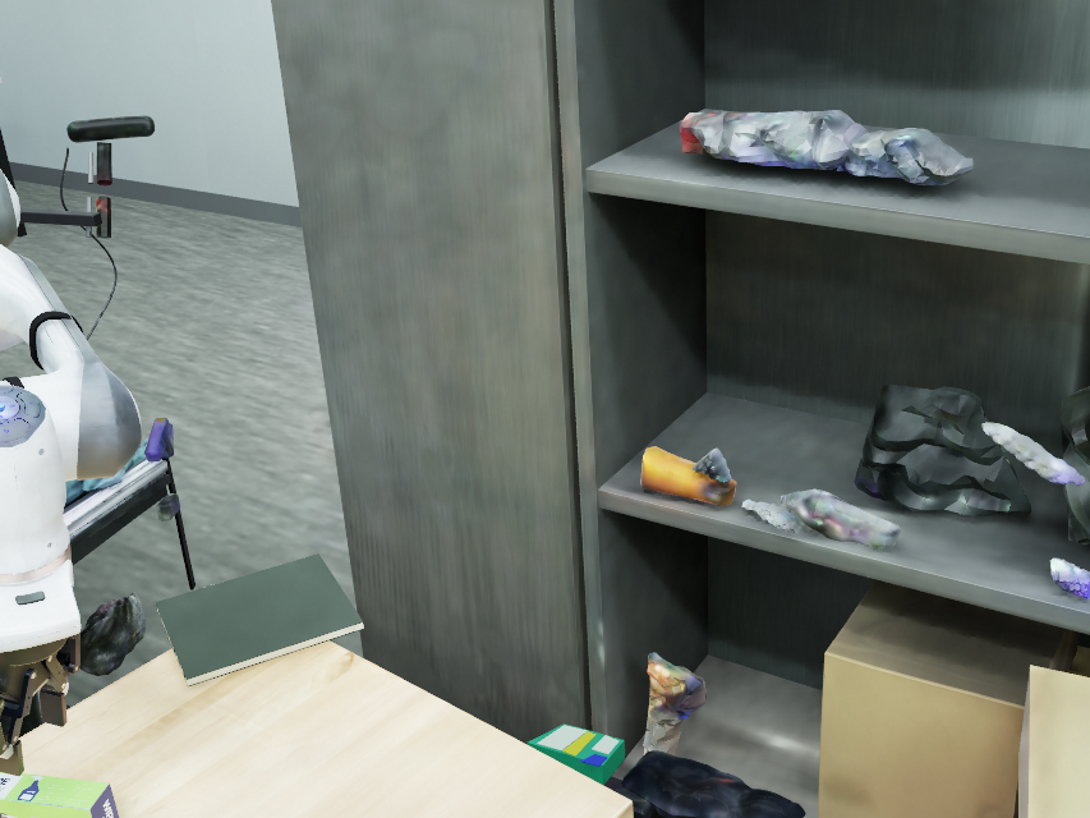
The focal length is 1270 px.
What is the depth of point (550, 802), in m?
1.20
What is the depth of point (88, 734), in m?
1.31
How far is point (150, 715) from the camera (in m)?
1.33
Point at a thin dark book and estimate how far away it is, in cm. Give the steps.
Pixel: (243, 629)
Edges: (171, 644), (341, 588)
Apparent size = √((341 - 171)² + (644 - 588)²) = 179 px
Real size ≈ 19.9 cm
Depth = focal length × real size / apparent size = 1270 × 19.9 / 179 = 141.2 cm
